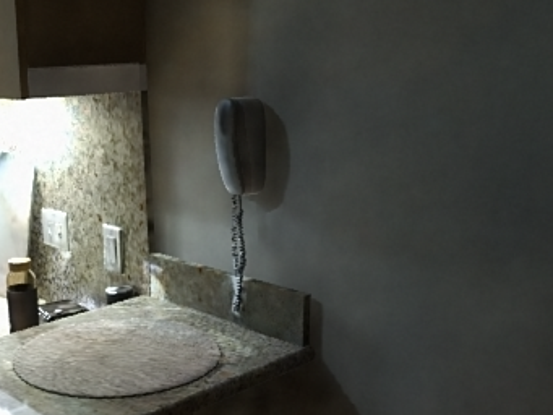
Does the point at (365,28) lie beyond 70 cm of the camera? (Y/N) Y.
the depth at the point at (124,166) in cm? 179
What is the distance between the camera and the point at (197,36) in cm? 161
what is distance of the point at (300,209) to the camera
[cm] 150
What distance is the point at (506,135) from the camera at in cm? 123
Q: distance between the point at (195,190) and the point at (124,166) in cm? 22
